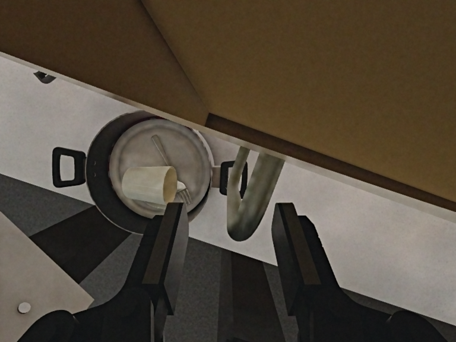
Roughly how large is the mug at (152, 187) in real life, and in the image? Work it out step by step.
Physical span ≈ 10.9 cm
Edges: (122, 187), (176, 187)
Span in the image = 176 - 122 = 54 px
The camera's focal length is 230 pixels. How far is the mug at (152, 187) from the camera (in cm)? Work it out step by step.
Depth = focal length × physical span / span in the image = 230 × 10.9 / 54 = 46.4 cm
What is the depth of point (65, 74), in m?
0.03
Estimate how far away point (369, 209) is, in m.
0.56
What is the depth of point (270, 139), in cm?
21.3
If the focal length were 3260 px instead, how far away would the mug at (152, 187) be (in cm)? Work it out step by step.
Depth = focal length × physical span / span in the image = 3260 × 10.9 / 54 = 658.0 cm
